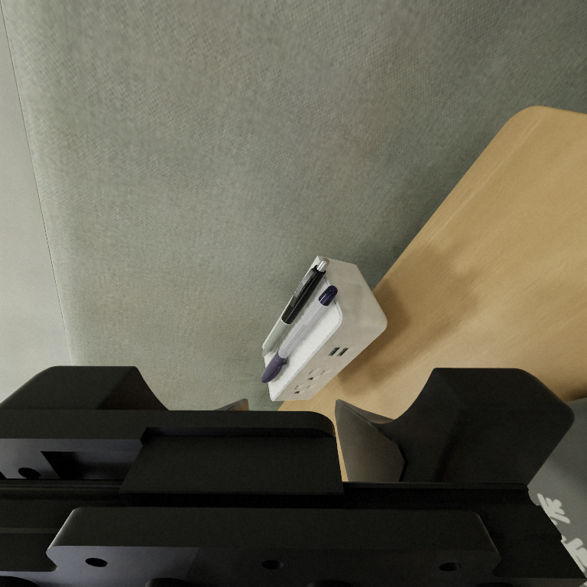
what depth is the purple pen at column 276, row 369 at
In inches, please. Roughly is fine. Say it as you would aloud.
ten inches
Not the pixel distance, the real one: how far is the black pen at column 299, row 301 from the purple pen at column 276, row 369 (inches)? Roughly is fine. Say it as you would aloud.
three inches
Measure the straight-line distance from the surface at column 4, row 394 to the surface at column 38, row 348. In inches, please. Roughly is fine. Say it as you would aloud.
seven inches
Quick one: the black pen at column 299, row 301 or the surface at column 401, row 169, which is farther out from the camera?
the surface at column 401, row 169
From where the camera stands, is the surface at column 4, row 394 or the surface at column 511, row 43 closer?
the surface at column 511, row 43
How far from the camera would you say the surface at column 414, row 92 is (inches)? Roughly is fine. Say it as you would aloud.
nine inches
Is the surface at column 261, row 80 or is the surface at column 38, row 348 the farther one from the camera?
the surface at column 38, row 348
